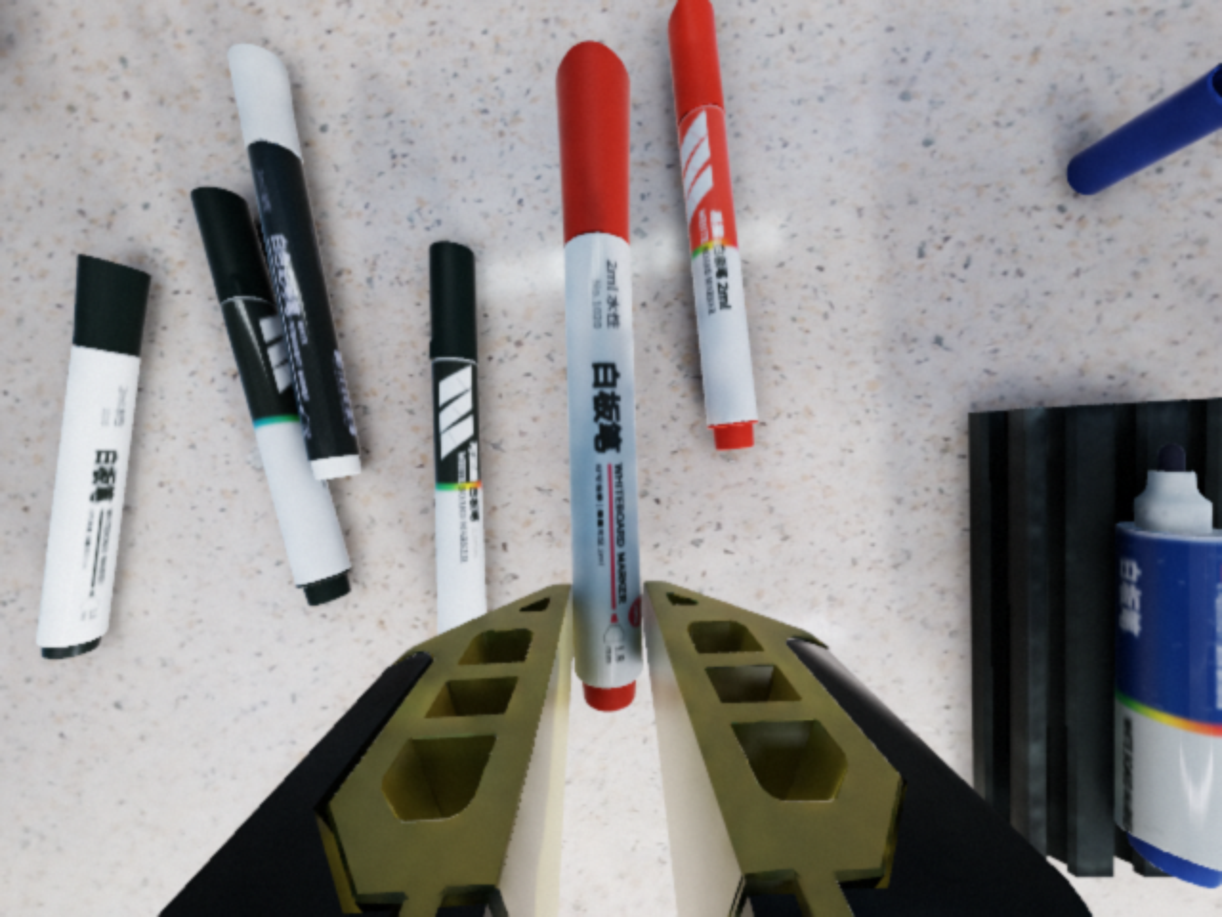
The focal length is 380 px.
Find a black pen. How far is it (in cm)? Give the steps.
Location: (298, 331)
Edges: (271, 141), (338, 477)
Apparent size = sqrt((338 - 271)^2 + (477 - 141)^2) = 343 px
Real size: about 11.3 cm
Depth = focal length * real size / apparent size = 380 * 11.3 / 343 = 12.5 cm
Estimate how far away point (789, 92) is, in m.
0.130
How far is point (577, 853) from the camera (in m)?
0.145
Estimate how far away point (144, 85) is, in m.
0.139
